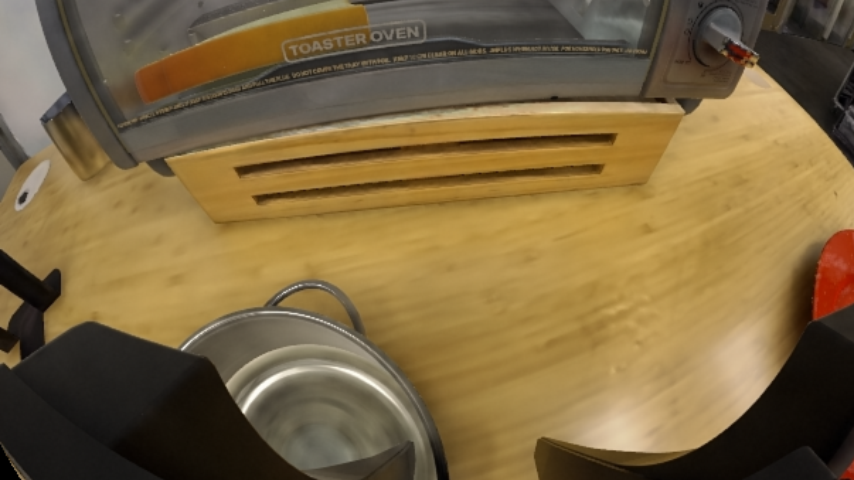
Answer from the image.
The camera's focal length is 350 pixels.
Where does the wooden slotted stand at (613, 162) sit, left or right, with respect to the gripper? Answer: right
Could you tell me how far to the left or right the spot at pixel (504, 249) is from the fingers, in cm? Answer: right 2.1 cm
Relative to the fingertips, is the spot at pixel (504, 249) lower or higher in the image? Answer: higher
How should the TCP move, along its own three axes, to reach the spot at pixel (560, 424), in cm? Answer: right 4.1 cm, then down 2.0 cm, then forward 2.7 cm
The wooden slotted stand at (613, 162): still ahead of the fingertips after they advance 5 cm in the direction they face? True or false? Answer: true
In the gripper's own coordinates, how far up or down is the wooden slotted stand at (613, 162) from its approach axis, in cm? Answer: up 9.2 cm
